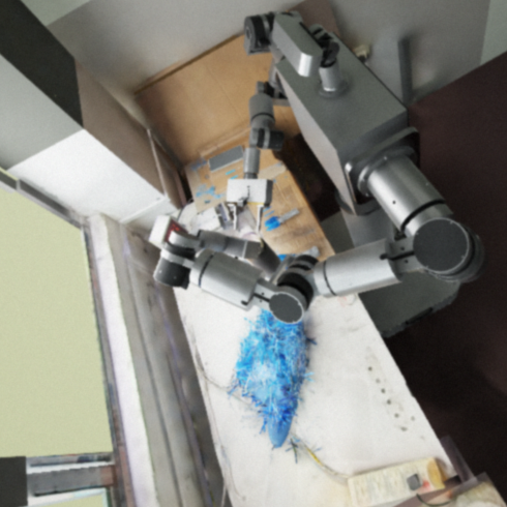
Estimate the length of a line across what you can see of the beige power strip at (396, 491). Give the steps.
Actual size ~ 23.5 cm
Endpoints: (352, 502), (442, 480)
Size in the image = sqrt((442 - 352)**2 + (502 - 480)**2) = 93 px
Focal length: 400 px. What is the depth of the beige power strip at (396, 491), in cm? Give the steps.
Depth = focal length * actual size / size in the image = 400 * 23.5 / 93 = 101.1 cm
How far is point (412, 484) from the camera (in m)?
0.99
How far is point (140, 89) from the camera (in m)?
1.68
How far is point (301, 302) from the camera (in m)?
0.76
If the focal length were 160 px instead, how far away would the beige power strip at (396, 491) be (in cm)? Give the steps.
Depth = focal length * actual size / size in the image = 160 * 23.5 / 93 = 40.4 cm
